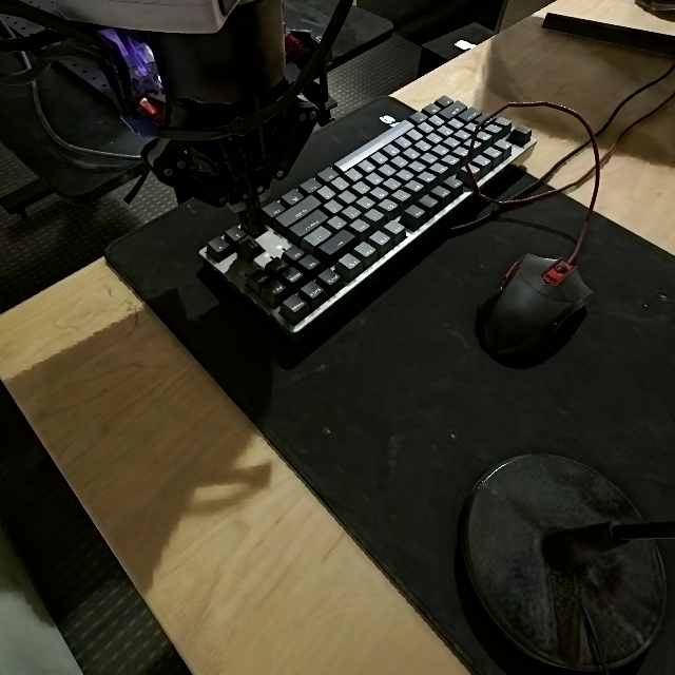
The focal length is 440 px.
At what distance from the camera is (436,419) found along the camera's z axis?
1.097 ft

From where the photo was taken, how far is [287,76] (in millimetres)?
647

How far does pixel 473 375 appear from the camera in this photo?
0.355 m

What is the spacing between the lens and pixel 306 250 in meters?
0.390

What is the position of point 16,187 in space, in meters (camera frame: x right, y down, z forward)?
(-1.158, -0.542, 1.590)

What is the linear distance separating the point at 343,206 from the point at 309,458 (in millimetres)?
236

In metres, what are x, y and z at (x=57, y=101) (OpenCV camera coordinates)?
(-0.382, -0.322, 0.602)

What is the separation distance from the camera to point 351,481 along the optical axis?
30.9cm

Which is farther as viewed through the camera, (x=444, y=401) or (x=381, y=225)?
(x=381, y=225)

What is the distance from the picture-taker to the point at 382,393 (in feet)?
1.131

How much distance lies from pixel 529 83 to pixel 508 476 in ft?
1.799

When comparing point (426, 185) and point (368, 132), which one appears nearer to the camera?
point (426, 185)

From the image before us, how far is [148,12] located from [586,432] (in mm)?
362

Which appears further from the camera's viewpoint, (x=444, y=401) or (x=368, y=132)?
(x=368, y=132)

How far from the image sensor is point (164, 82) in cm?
25.1

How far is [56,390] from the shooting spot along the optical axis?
1.129 ft

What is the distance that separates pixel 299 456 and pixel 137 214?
147.3 cm
